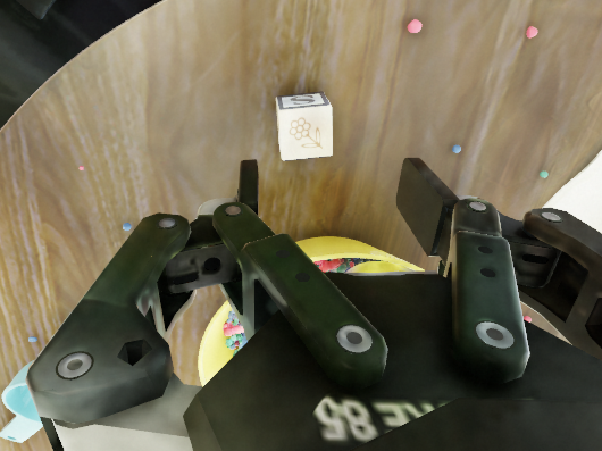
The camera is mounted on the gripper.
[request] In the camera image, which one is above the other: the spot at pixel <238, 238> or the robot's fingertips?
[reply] The robot's fingertips.
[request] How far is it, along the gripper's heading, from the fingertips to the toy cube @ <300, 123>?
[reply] 0.068 meters.
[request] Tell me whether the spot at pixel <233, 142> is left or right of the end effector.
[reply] Left.
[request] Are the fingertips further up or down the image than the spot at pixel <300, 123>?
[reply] Down.
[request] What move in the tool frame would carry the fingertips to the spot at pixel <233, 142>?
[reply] Left: 0.042 meters, down: 0.020 meters and forward: 0.098 meters.
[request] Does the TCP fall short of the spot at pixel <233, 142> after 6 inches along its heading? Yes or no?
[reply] No.
